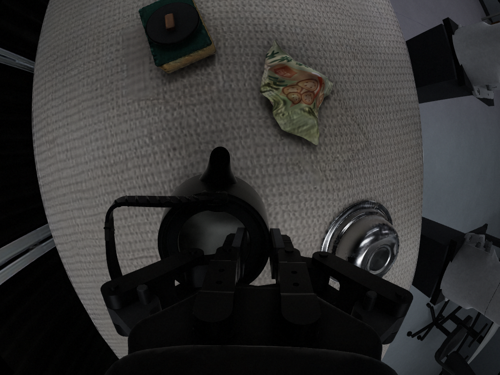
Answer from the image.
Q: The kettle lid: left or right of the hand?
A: left
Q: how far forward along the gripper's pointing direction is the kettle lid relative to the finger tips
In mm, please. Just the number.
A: 44
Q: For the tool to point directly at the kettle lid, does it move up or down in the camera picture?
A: up
